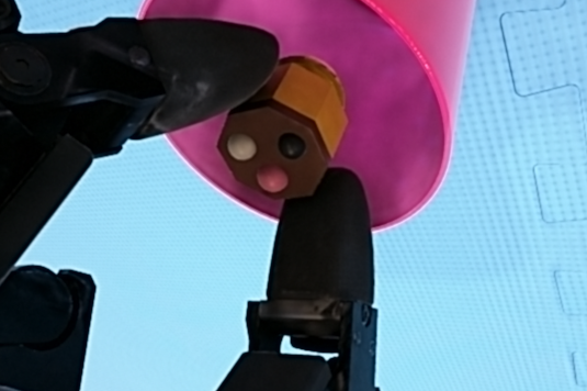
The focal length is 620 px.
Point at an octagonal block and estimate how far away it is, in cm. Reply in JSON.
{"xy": [293, 100], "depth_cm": 12.5}
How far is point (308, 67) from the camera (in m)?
0.14
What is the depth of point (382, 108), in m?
0.18
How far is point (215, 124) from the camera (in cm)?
16.5
